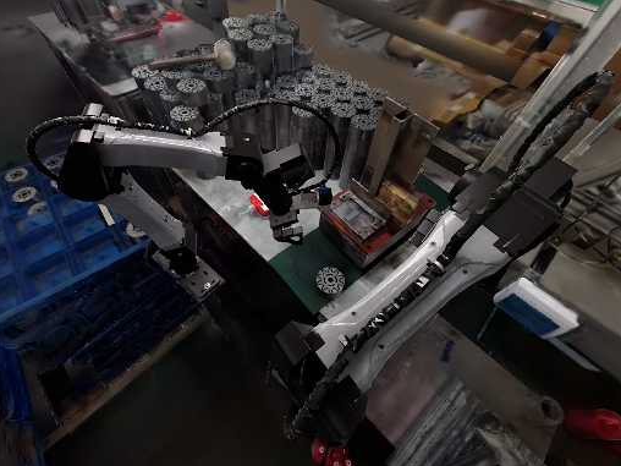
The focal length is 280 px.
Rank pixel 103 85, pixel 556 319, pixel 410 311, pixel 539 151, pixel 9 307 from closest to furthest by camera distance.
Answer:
pixel 539 151 < pixel 410 311 < pixel 9 307 < pixel 556 319 < pixel 103 85

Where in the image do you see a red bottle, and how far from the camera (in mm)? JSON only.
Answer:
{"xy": [581, 418], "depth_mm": 1200}

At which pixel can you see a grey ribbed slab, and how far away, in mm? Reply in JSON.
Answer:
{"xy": [423, 447], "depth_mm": 713}

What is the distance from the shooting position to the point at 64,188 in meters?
0.427

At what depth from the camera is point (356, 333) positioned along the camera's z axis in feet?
0.750

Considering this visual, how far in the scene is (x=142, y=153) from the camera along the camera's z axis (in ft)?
1.400

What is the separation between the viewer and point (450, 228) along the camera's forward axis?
242mm

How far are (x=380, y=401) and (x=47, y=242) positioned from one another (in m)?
1.076

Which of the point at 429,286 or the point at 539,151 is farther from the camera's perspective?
the point at 429,286

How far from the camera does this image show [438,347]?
2.912 feet

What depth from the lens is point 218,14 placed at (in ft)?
4.508

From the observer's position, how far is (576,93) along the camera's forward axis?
0.274 metres

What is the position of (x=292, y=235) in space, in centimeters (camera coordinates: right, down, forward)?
(-3.9, 0.5, 61.0)

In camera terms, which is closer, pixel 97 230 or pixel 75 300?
pixel 75 300

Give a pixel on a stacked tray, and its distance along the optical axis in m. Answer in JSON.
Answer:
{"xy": [38, 355], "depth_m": 0.748}

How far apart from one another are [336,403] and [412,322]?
0.085 meters

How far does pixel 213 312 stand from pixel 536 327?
46.28 inches

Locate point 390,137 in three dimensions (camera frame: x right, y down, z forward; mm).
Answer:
(163, -194, 571)

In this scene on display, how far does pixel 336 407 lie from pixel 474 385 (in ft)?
2.765

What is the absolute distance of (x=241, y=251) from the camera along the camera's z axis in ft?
4.741

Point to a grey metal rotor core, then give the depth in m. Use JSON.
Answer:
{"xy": [335, 281], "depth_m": 0.756}
